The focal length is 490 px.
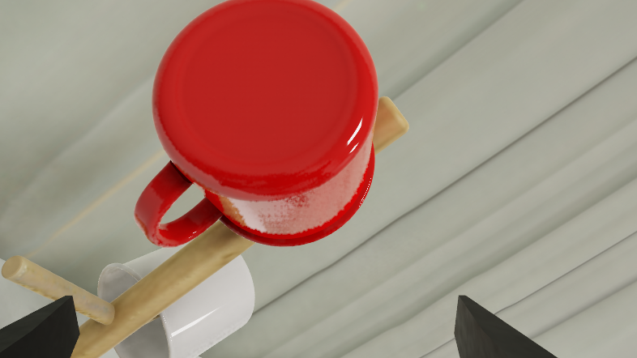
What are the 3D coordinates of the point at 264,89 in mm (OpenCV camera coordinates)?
(-15, -26, 139)

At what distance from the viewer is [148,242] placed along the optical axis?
1.350 feet

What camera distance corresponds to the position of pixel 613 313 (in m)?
0.671

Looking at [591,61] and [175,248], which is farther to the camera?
[591,61]

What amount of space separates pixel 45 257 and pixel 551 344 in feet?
2.081

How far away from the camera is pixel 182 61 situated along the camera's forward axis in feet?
0.463

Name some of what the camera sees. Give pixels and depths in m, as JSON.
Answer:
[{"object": "red mug", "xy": [297, 90], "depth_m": 0.138}]

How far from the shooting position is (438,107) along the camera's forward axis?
1.301ft

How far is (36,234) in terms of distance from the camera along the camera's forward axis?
38.5 centimetres

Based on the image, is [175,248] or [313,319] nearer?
[175,248]

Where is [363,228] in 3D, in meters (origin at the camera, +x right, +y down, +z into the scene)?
(0.042, 0.047, 0.464)

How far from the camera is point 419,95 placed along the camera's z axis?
1.271ft

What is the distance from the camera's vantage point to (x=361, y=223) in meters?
0.459

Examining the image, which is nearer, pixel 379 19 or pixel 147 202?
pixel 147 202

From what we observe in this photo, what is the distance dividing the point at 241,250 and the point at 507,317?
0.490 meters

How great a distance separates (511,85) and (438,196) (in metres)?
0.123

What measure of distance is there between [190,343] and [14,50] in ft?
0.690

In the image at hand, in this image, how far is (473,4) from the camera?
349 mm
